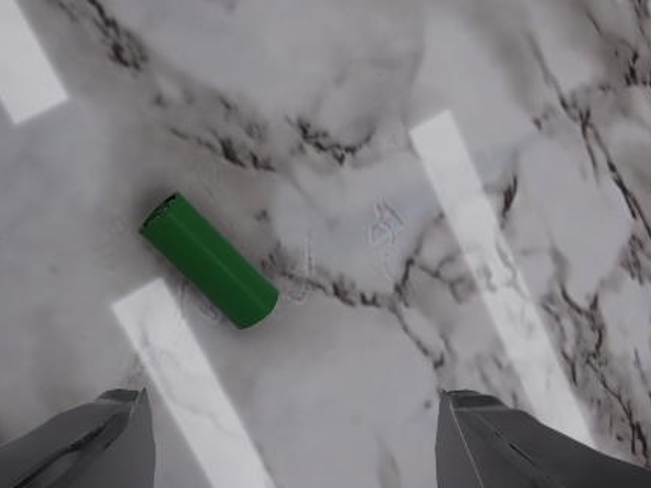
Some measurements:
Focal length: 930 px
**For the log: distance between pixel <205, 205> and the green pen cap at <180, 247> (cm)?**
1.6 cm

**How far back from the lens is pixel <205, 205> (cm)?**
20.1 cm

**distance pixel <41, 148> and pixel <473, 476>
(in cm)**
12.6 cm

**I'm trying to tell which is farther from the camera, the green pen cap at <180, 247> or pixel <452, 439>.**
the green pen cap at <180, 247>

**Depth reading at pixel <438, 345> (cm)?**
22.5 cm

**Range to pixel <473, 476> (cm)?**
9.2 cm

